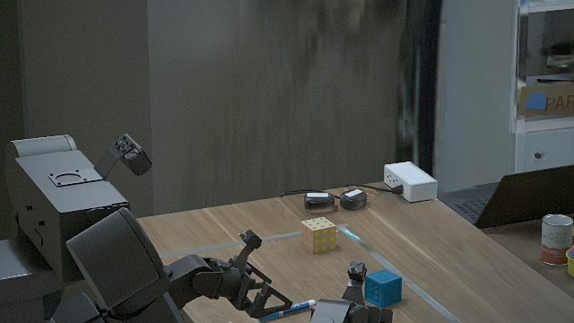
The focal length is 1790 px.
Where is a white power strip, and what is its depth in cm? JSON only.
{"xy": [427, 191], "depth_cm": 406.9}
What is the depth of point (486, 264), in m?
3.742
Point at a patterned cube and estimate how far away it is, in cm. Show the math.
Location: (313, 241)
Edge pixels: (300, 235), (336, 235)
Size in the image = 336 - 300 = 36 px
Actual size ≈ 7.8 cm
Distance from the camera = focal length · actual size / size in the image = 1790 · 7.8 / 36 = 387.8 cm
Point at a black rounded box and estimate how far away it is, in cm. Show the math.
Location: (321, 205)
Edge pixels: (304, 202), (334, 202)
Size in the image = 334 - 304 = 30 px
Actual size ≈ 6.8 cm
Distance from the camera = focal length · actual size / size in the image = 1790 · 6.8 / 30 = 405.7 cm
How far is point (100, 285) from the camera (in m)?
2.620
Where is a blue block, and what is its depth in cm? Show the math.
Location: (385, 281)
Edge pixels: (364, 288), (401, 288)
Size in the image = 401 - 364 = 37 px
Actual size ≈ 7.5 cm
Distance from the camera = focal length · actual size / size in the image = 1790 · 7.5 / 37 = 362.8 cm
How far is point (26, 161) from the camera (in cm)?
290.8
